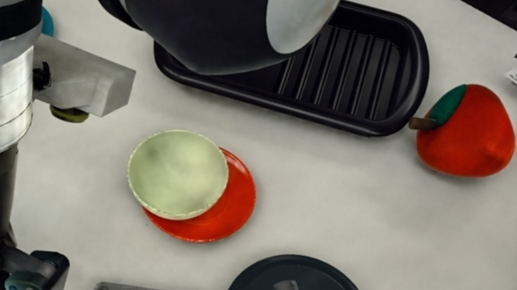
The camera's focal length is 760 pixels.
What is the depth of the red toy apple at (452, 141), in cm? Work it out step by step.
True size ~ 7.8 cm
Endpoints: (419, 158), (507, 114)
Size in pixels = sqrt((507 - 419)**2 + (158 - 114)**2) = 98 px
Depth = focal length * true size / size in pixels = 760 * 7.8 / 98 = 60.5 cm
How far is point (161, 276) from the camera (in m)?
0.606
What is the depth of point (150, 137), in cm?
62.6
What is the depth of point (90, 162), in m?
0.663
